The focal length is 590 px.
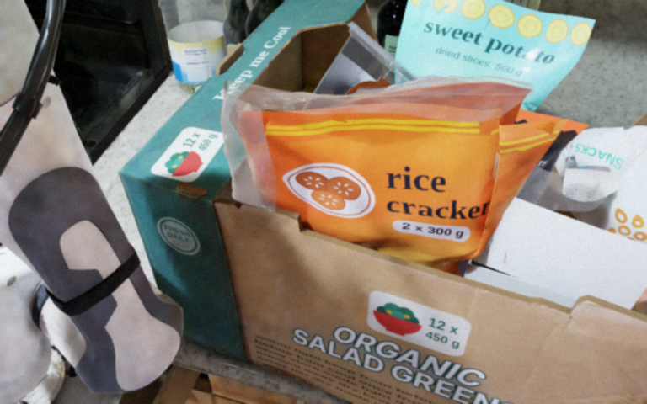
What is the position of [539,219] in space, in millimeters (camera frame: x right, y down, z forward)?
(180, 14, 493)

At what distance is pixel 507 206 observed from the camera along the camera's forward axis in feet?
1.654

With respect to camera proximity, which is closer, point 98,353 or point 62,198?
point 62,198

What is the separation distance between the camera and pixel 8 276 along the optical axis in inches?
18.85

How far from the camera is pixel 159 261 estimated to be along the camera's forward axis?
65.3 cm

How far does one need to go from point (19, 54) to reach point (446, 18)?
1.837 feet

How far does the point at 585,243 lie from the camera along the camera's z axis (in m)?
0.487

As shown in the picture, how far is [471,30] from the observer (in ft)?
2.473

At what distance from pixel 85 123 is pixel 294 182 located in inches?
25.64

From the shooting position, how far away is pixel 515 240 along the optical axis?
51.6cm

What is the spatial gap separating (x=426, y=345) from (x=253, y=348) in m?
0.238

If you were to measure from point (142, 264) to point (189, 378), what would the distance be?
0.576ft

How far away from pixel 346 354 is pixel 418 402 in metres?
0.095

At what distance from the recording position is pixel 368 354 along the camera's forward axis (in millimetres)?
609

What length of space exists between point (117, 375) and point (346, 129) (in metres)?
0.275

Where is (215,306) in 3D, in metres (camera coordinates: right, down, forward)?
(-0.122, 0.118, 0.665)

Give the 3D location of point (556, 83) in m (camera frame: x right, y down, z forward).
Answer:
(0.288, -0.146, 0.731)

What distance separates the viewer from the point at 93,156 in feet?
3.263

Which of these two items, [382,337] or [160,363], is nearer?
[160,363]

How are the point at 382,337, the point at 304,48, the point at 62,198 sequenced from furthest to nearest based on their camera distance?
the point at 304,48
the point at 382,337
the point at 62,198

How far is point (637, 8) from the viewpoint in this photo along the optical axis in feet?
2.903

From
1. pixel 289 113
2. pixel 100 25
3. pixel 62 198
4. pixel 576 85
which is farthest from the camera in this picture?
pixel 100 25
